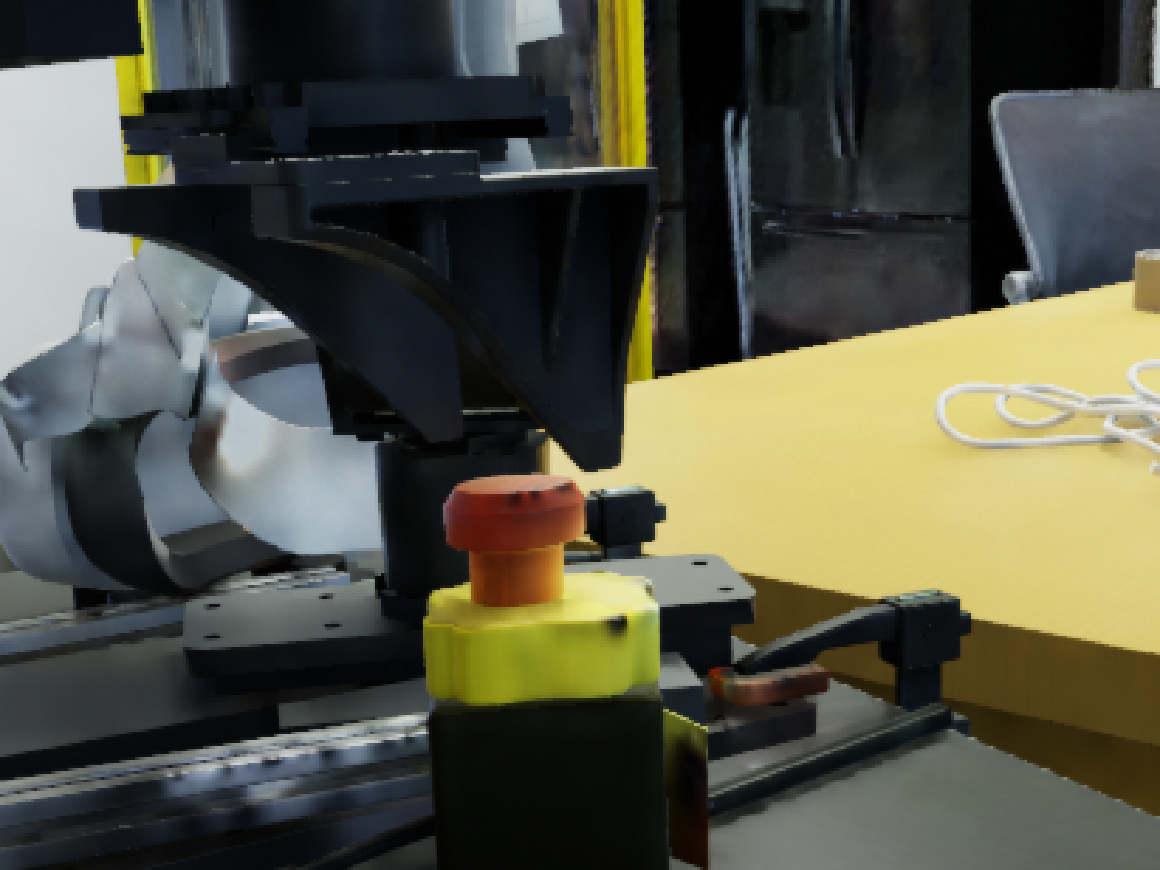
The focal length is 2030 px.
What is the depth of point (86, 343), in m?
0.741
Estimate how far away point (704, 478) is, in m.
1.173
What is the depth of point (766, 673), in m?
0.722
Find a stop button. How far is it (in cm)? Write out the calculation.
Position in the image: (619, 769)
Edge pixels: (429, 704), (660, 689)
Apparent span = √((660 - 429)² + (704 - 689)²) = 231 px
True span ≈ 6.4 cm
Depth = focal length · true span / apparent span = 2030 · 6.4 / 231 = 56.2 cm
